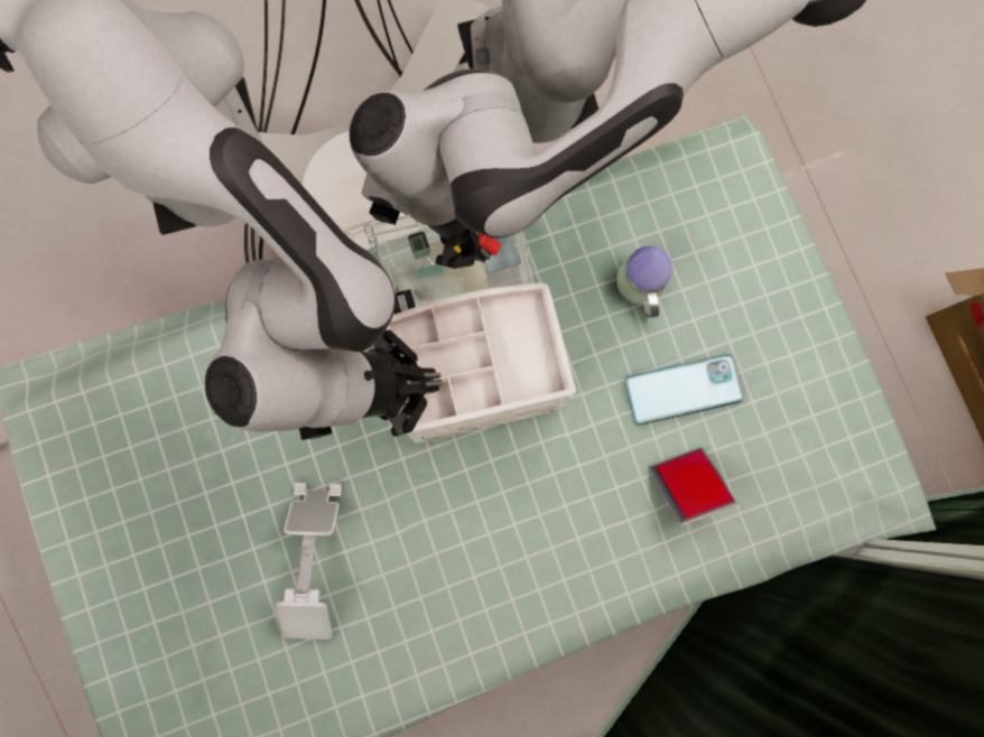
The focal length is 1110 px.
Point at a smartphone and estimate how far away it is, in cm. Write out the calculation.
Pixel: (659, 394)
Endpoints: (628, 401), (737, 377)
Apparent size = sqrt((737 - 628)^2 + (401 - 377)^2) = 112 px
Actual size ≈ 16.4 cm
Depth = focal length * actual size / apparent size = 1110 * 16.4 / 112 = 162.5 cm
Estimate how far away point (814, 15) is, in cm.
116.4
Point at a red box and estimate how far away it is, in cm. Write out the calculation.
Pixel: (712, 518)
Endpoints: (680, 453), (715, 540)
Apparent size = sqrt((715 - 680)^2 + (540 - 453)^2) = 94 px
Actual size ≈ 13.1 cm
Depth = focal length * actual size / apparent size = 1110 * 13.1 / 94 = 154.7 cm
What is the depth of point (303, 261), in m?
1.037
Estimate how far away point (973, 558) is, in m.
1.249
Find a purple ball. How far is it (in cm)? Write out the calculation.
Pixel: (651, 277)
Endpoints: (626, 268), (672, 268)
Apparent size = 672 - 626 = 46 px
Actual size ≈ 6.3 cm
Depth = focal length * actual size / apparent size = 1110 * 6.3 / 46 = 152.0 cm
